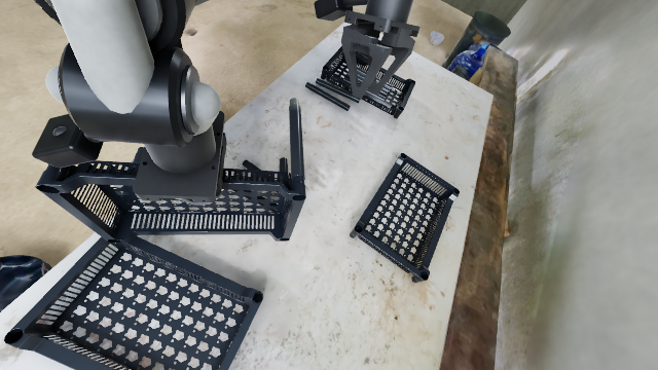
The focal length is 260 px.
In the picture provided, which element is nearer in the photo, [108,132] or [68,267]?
[108,132]

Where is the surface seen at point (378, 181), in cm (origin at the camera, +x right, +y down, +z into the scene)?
(12.1, -0.9, 63.7)

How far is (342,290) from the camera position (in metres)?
0.484

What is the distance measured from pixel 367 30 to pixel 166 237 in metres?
0.459

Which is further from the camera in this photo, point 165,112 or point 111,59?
point 165,112

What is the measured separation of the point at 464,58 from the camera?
1763 mm

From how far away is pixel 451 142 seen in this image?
784mm

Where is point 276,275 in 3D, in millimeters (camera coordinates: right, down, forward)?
(-94, 162, 467)

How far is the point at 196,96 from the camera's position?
0.506 ft

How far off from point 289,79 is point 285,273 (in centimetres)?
53.1

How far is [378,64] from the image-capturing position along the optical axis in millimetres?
335

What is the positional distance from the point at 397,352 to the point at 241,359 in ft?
0.850

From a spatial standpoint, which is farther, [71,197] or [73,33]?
[71,197]

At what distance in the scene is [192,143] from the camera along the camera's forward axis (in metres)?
0.212

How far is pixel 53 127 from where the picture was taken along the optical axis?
0.222 m

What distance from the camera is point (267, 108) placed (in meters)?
0.664

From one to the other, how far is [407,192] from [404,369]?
14.13 inches
